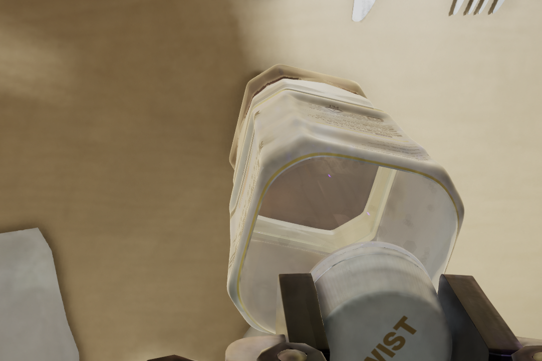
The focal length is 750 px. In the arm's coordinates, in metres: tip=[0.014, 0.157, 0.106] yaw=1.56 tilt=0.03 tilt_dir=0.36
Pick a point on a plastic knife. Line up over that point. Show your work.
Plastic knife: pixel (361, 4)
Going straight down, the gripper lands at: (309, 151)
Offset right in the picture: about 0.030 m
Offset up in the picture: about 0.052 m
Picture right, in the arm's axes = (cos(yaw), sin(yaw)) = (cos(1.56), sin(1.56)) = (0.011, 1.000)
Picture up, in the arm's axes = (-sin(yaw), cos(yaw)) = (-1.000, 0.011)
Move = offset right * picture right + offset up * picture up = 0.030 * (0.011, 1.000) + 0.052 * (-1.000, 0.011) = (-0.052, 0.031) m
New position = tip + move = (0.014, 0.157) + (-0.052, 0.031) = (-0.038, 0.188) m
Distance to move = sqrt((-0.052)^2 + 0.031^2) = 0.061 m
Lined up before the move (within 0.02 m)? 0.061 >= 0.02, so no
